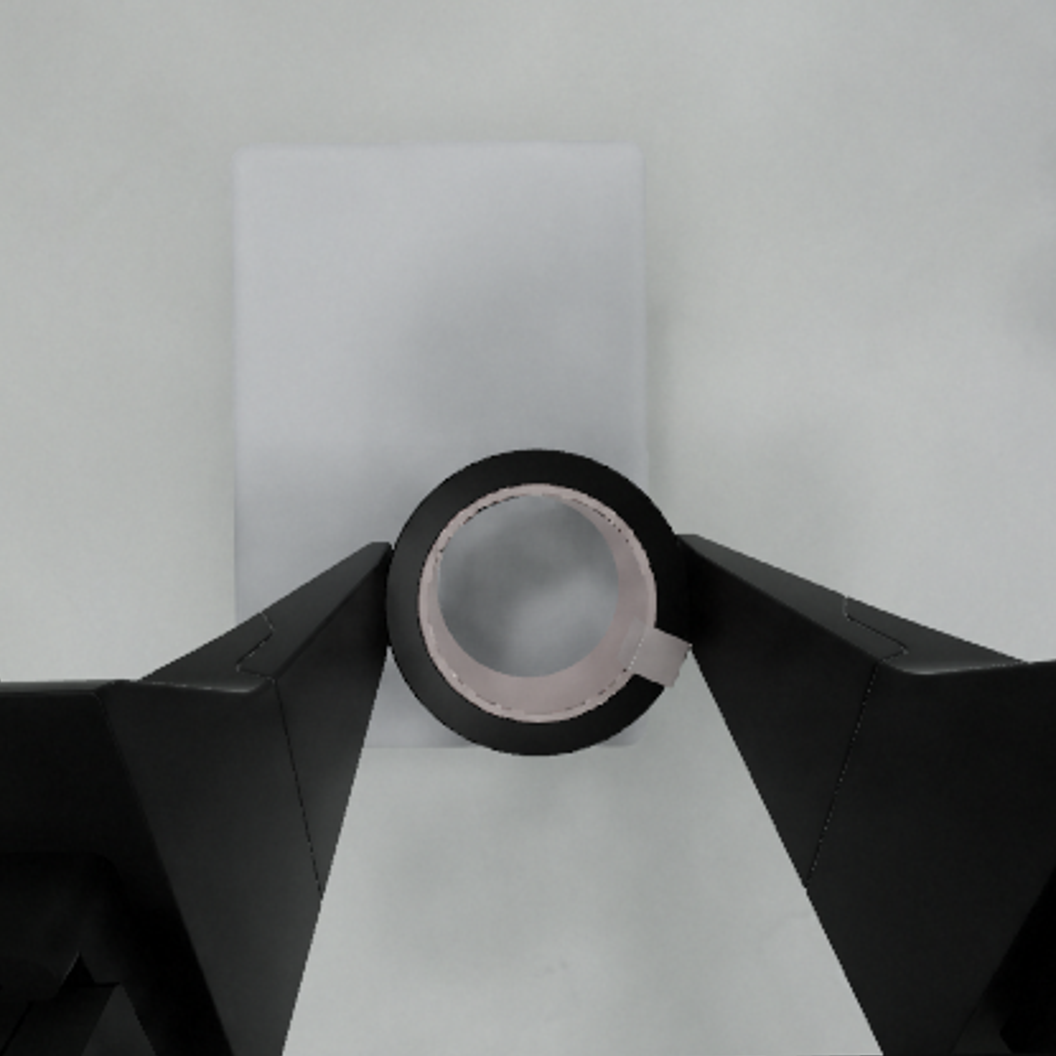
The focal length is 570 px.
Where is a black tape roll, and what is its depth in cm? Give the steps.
Position in the image: (645, 665)
Edge pixels: (384, 601), (691, 601)
Apparent span = 691 − 384 = 307 px
Actual span ≈ 5.4 cm
Distance from the camera = focal length × actual span ÷ apparent span = 570 × 5.4 ÷ 307 = 10.0 cm
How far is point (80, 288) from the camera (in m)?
0.195
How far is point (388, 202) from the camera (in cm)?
13.9
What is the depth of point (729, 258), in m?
0.193
